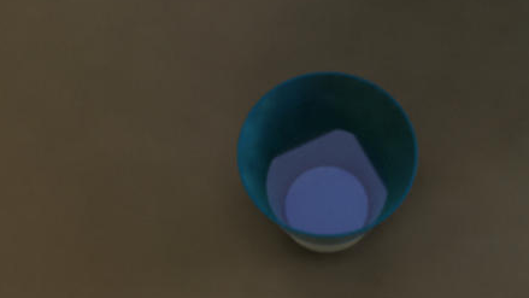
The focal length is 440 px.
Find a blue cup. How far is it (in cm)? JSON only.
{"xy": [307, 164], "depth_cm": 22.8}
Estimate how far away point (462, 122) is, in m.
0.285
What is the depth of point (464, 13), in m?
0.318
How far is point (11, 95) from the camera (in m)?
0.292
